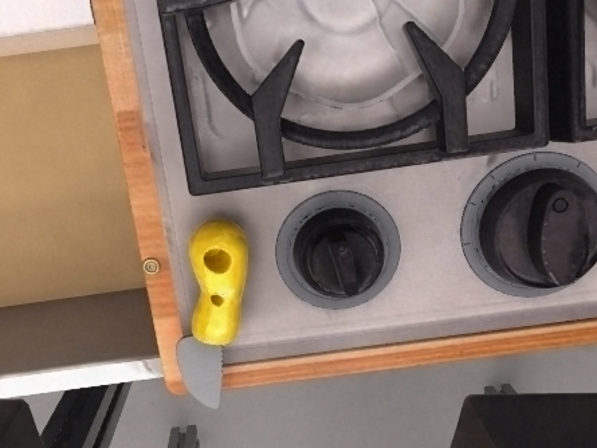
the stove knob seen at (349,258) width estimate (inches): 1.4
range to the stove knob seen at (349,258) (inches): 7.9
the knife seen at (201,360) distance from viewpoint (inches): 8.8
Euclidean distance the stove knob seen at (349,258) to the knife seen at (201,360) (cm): 7.7
